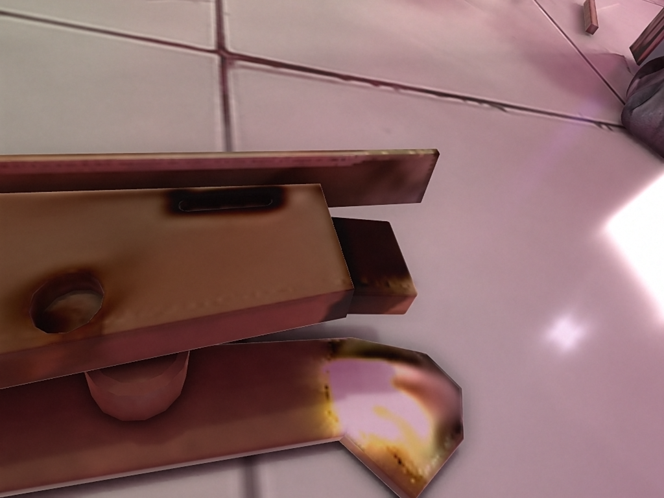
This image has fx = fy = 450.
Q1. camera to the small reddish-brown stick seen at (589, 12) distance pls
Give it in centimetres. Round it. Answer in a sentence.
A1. The small reddish-brown stick seen at (589, 12) sits about 43 cm away.

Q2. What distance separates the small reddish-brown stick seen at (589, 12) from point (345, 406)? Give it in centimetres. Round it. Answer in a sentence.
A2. My estimate is 48 cm.

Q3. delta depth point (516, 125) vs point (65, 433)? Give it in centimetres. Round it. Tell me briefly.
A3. Approximately 17 cm.

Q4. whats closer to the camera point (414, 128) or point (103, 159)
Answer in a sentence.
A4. I'd say point (103, 159).

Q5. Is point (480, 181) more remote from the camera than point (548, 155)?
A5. no

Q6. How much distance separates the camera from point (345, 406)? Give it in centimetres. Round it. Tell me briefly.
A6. 12 cm from the camera.

